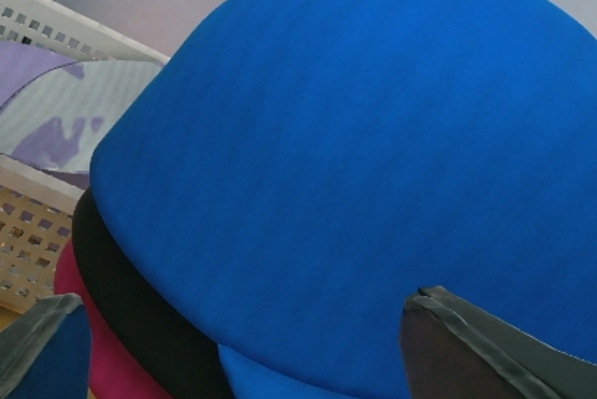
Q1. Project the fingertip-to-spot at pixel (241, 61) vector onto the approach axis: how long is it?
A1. About 101 mm

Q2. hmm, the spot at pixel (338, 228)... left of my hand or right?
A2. Right

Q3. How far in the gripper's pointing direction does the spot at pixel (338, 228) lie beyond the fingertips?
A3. About 53 mm

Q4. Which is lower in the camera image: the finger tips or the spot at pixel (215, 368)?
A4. The spot at pixel (215, 368)

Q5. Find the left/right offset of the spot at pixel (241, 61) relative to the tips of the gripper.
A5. 10 mm to the right

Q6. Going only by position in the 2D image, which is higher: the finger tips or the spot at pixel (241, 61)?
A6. The spot at pixel (241, 61)

